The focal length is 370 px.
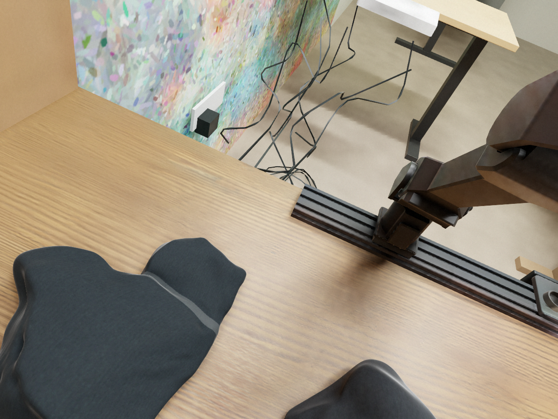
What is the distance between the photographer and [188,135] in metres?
1.20

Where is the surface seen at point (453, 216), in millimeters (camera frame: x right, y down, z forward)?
(194, 8, 408)

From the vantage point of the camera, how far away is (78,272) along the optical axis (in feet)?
1.18

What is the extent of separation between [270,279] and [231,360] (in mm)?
113

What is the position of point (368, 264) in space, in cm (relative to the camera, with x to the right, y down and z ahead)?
(12.8, 7.9, 52.4)

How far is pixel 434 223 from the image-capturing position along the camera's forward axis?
1830 mm

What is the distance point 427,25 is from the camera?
1313 millimetres

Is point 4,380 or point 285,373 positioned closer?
point 4,380

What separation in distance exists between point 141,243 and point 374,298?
0.31 meters

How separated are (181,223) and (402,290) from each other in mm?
316

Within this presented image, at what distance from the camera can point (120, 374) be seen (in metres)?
0.31

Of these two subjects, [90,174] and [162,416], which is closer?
[162,416]

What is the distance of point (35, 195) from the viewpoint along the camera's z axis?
45.5cm

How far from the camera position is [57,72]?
0.56m

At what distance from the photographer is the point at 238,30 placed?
1.22 m

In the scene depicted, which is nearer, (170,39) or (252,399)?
(252,399)

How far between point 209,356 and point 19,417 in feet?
0.53

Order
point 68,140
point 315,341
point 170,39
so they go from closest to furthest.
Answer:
point 315,341, point 68,140, point 170,39

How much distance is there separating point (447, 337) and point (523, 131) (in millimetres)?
389

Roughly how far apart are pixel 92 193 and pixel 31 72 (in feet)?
0.65

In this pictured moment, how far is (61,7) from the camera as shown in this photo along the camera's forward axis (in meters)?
0.51

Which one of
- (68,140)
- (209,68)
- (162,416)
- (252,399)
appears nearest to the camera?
(162,416)

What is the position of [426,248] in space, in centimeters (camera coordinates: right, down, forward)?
(22.0, 5.9, 54.8)
